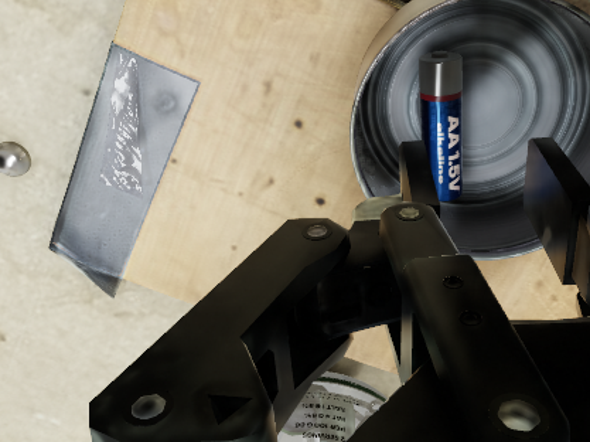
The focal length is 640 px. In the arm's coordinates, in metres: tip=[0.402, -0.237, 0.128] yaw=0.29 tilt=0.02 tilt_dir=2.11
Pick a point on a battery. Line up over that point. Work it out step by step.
Battery: at (433, 123)
Going straight down, the gripper lands at: (454, 123)
Offset right in the image: about -0.007 m
Offset up in the image: about 0.000 m
Image right, in the arm's axes = (cos(yaw), sin(yaw)) = (cos(0.29), sin(0.29)) = (0.958, 0.286)
Image up, in the arm's axes = (-sin(yaw), cos(yaw)) = (-0.286, 0.958)
Move = offset right * image right + offset up * image up = -0.007 * (0.958, 0.286) + 0.000 * (-0.286, 0.958) = (-0.007, -0.002) m
Target = tip + move = (0.402, -0.237) + (-0.007, -0.002) = (0.395, -0.239) m
Length of the move = sqrt((-0.007)^2 + (-0.002)^2) = 0.007 m
Lined up to begin with (within 0.02 m)? 0.007 < 0.02, so yes
